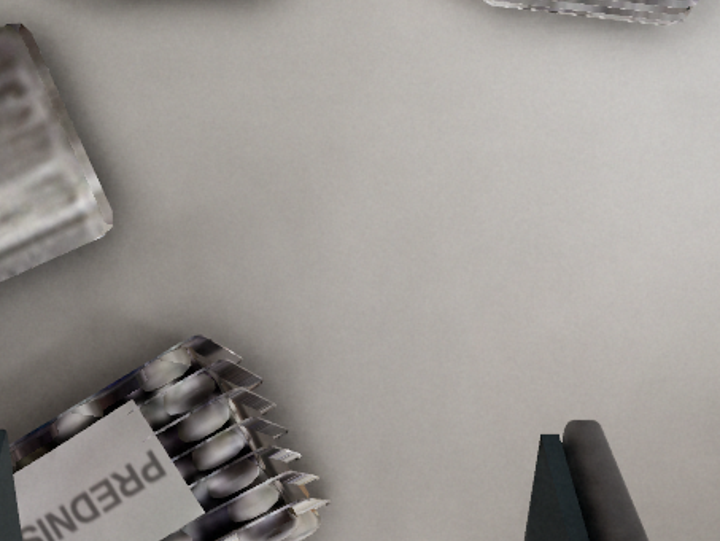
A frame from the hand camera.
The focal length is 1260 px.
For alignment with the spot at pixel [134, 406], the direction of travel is left.
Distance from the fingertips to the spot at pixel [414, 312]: 122 mm.
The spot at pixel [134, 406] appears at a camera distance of 225 mm.
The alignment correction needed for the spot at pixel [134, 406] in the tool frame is 24 mm left and 47 mm down.
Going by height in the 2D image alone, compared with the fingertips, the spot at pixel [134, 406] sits higher.
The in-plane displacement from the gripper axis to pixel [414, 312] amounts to 31 mm right and 56 mm down.
